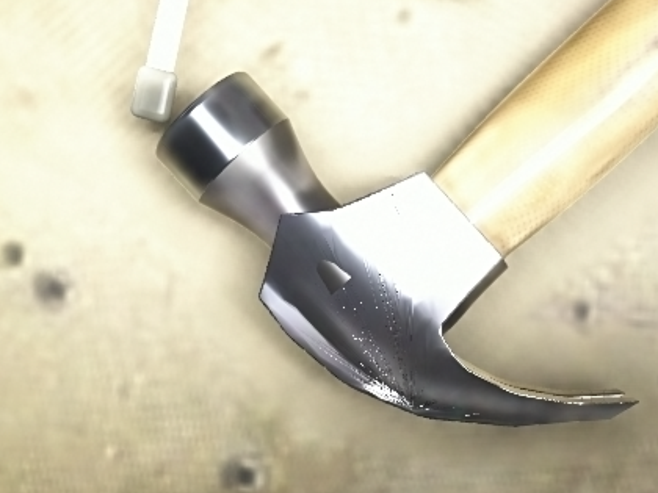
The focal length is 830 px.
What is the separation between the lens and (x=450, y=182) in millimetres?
162

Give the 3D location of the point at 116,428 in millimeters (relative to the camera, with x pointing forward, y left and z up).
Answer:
(183, 47, -40)

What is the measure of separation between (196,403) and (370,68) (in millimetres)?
82

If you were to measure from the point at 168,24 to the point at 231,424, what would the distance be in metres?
0.085

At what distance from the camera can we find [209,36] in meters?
0.182

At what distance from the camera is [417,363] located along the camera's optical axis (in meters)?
0.161

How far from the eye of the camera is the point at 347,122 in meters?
0.181

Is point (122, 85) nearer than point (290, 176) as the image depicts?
No

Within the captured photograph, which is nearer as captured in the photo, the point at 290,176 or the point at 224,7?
the point at 290,176

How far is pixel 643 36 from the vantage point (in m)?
0.159

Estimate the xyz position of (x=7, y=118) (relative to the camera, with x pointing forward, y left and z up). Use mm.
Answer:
(183, 70, 28)

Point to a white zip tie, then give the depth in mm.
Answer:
(160,74), 161 mm

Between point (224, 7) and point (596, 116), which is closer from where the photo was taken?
point (596, 116)

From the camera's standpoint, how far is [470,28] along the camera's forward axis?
18.0 centimetres

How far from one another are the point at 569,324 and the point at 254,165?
3.04 inches

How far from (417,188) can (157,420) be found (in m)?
0.078

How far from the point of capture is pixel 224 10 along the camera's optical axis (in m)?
0.182

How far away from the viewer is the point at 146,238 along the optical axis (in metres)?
0.182
